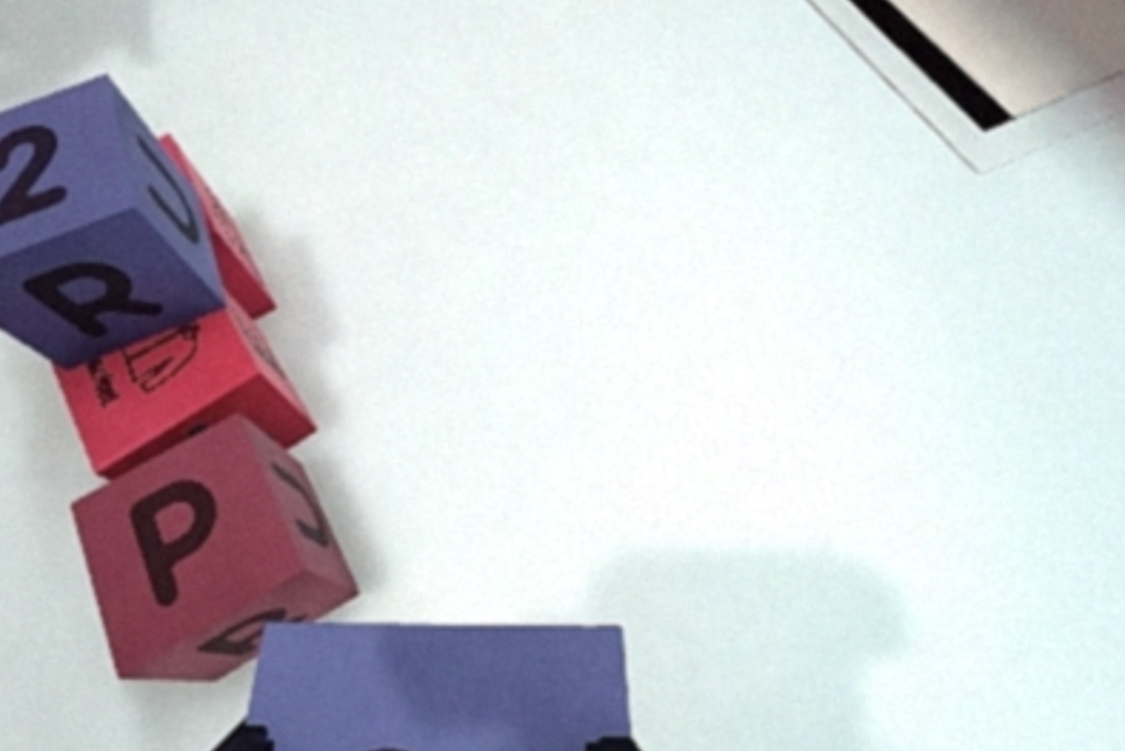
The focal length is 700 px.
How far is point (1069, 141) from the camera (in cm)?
26.5
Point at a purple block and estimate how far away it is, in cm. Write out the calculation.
Position in the image: (38, 204)
Opposite edges: (15, 105), (105, 354)
Span in the image = √((105 − 15)² + (354 − 105)²) = 265 px
Real span ≈ 6.9 cm
Depth = focal length × real span / span in the image = 700 × 6.9 / 265 = 18.2 cm
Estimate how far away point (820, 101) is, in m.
0.28
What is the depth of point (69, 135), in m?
0.18
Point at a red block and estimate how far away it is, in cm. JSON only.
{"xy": [184, 535], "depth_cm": 18.0}
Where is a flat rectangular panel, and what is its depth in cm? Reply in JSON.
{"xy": [1020, 24], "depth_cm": 29.2}
